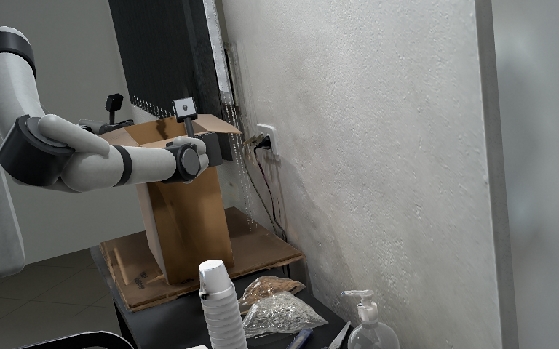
Say the depth of the flat cardboard sheet @ (127, 262).
1) 0.30 metres 2) 0.97 metres 3) 1.74 metres 4) 0.54 metres
3
Taking point (10, 91) as the reference, how far behind it is the white wall socket @ (272, 135) in depth?
1) 0.62 metres 2) 0.38 metres
1
Where along the depth axis is the blue utility knife @ (296, 344), counting from the camera?
1) 0.72 metres 2) 1.20 metres 3) 0.44 metres 4) 0.26 metres
2
Can you tell if point (74, 344) is more than 1.3 metres away from the camera?
1) No 2) Yes
1
Tell me the distance between the camera and point (40, 318).
1) 1.47 metres 2) 3.06 metres
2
